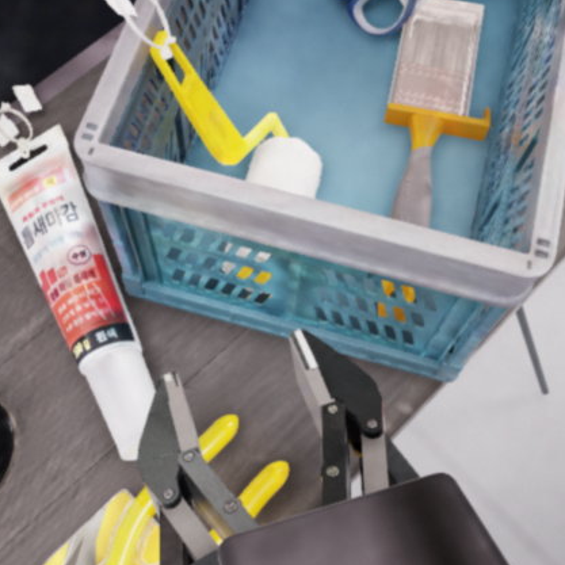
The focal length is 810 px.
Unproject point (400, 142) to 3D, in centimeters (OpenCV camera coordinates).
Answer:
(7.4, -8.8, 51.0)

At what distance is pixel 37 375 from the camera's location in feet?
1.481

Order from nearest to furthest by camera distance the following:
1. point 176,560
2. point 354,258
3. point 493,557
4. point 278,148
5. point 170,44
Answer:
point 493,557
point 176,560
point 354,258
point 170,44
point 278,148

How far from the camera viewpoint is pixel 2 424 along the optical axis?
0.435 meters

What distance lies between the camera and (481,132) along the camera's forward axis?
0.503 meters

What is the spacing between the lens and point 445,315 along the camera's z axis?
15.13 inches

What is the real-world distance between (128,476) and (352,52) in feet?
1.004

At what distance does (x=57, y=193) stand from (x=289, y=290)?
0.521 ft

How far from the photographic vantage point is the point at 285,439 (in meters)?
0.441

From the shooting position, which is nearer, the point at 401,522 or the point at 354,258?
the point at 401,522

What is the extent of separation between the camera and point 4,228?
487 mm

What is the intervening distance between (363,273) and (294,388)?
0.111 m

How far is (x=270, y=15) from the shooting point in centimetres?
54.7

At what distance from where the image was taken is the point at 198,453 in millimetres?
280

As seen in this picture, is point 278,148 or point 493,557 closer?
point 493,557

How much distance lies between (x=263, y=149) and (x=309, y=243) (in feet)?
0.467

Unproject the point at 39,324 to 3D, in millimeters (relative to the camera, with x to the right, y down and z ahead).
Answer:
(-140, 24, 463)
